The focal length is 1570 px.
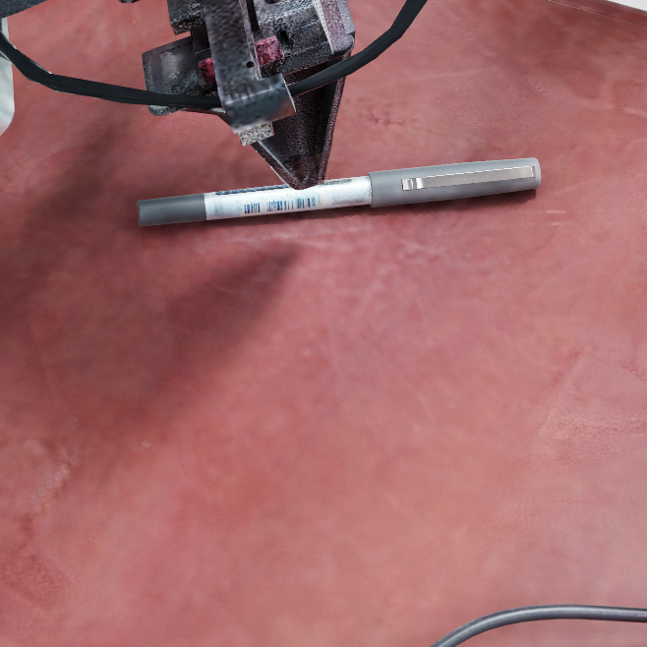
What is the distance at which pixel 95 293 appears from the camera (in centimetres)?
50.3

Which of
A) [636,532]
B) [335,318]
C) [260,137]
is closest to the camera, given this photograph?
[260,137]

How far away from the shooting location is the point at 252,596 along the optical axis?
42.2 centimetres

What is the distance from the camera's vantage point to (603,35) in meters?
0.601

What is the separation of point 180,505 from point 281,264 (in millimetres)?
102

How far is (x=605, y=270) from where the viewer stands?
51.0cm

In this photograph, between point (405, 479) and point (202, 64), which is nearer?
point (202, 64)

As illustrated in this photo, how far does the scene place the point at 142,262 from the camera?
51.3 centimetres

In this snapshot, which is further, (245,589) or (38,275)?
(38,275)

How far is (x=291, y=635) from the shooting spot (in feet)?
1.355

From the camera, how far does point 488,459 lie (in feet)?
1.492

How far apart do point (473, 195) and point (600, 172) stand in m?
0.048

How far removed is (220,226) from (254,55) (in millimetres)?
121

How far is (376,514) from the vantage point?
1.446ft

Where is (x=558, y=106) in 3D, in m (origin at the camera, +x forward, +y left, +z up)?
(0.570, -0.086, 0.079)

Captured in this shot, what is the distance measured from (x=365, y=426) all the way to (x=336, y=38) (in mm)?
114

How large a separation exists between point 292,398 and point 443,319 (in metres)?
0.058

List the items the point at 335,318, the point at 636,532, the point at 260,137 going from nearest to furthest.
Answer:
the point at 260,137 < the point at 636,532 < the point at 335,318

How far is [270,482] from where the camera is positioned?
0.449 metres

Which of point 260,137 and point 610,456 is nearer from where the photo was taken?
point 260,137

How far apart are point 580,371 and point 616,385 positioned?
0.012 m

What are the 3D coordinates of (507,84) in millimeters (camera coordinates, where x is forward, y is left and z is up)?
(580, -68, 88)

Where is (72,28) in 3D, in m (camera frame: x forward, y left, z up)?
(0.605, 0.097, 0.114)
